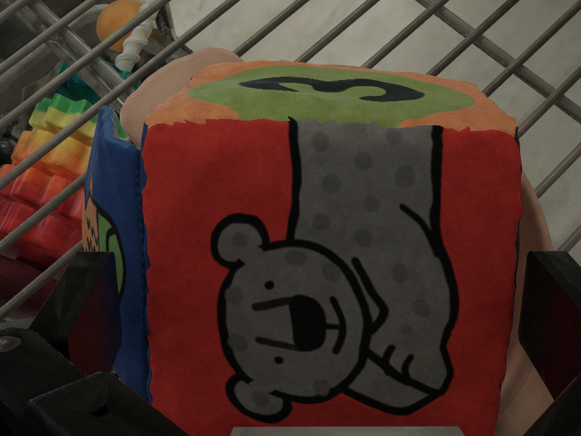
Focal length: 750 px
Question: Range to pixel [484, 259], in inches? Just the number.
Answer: 5.8

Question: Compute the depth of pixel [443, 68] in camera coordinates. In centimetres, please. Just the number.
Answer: 29.1

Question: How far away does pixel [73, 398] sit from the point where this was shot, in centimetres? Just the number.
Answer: 9.1

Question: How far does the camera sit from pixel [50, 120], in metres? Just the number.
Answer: 0.699

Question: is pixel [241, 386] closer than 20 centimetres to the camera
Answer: yes

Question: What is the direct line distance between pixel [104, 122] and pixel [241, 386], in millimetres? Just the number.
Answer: 71

